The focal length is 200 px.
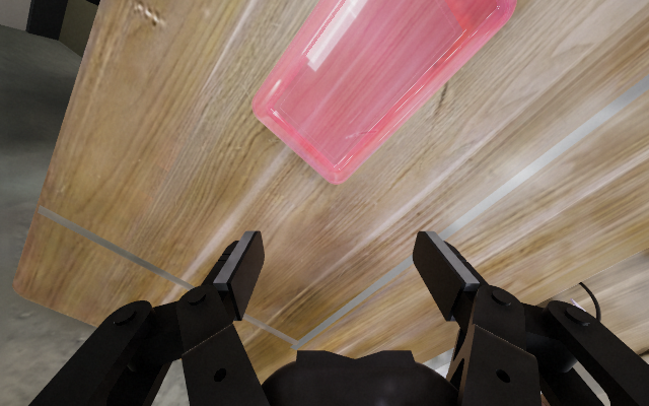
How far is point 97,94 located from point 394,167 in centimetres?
35.6

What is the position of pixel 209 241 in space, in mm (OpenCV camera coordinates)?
(-178, 59, 308)

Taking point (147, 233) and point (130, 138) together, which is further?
point (147, 233)

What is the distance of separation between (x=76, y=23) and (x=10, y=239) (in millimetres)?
1081

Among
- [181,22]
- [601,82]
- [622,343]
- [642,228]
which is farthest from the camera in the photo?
[642,228]

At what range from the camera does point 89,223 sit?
0.295m

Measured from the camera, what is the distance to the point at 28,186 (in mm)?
477

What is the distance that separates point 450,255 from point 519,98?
258mm

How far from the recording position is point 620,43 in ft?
0.668

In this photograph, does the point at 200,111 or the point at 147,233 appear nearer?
the point at 200,111

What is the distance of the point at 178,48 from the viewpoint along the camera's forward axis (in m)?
0.205

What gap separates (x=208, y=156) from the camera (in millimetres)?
253

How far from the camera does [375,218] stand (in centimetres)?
29.1

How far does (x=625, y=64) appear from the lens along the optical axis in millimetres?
211

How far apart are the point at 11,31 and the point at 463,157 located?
1569 mm

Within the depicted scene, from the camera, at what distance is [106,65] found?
0.212 meters

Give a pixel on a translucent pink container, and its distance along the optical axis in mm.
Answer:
(380, 75), 166 mm

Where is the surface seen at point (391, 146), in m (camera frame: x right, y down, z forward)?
(0.084, -0.070, 0.248)
